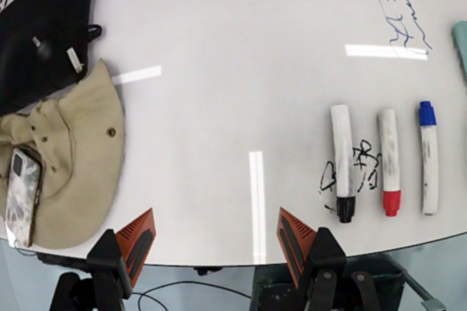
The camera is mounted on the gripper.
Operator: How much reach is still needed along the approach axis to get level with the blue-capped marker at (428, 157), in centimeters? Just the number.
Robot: 2.2
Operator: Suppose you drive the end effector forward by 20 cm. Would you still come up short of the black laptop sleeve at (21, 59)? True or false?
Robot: False.
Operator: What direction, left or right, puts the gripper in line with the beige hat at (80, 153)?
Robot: left
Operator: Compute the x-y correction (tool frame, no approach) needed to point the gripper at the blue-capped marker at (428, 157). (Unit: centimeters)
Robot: right 22.8; up 5.1
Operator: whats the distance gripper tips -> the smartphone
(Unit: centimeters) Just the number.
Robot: 31.1
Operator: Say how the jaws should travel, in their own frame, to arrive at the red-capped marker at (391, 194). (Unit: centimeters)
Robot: right 17.8; up 1.1; forward 1.6
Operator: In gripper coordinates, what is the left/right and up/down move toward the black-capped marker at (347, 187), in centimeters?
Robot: right 12.8; up 1.3
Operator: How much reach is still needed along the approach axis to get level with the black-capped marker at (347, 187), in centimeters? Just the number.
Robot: 2.9
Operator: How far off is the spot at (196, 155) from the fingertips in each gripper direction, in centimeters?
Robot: left 2.1; up 2.3; forward 8.8
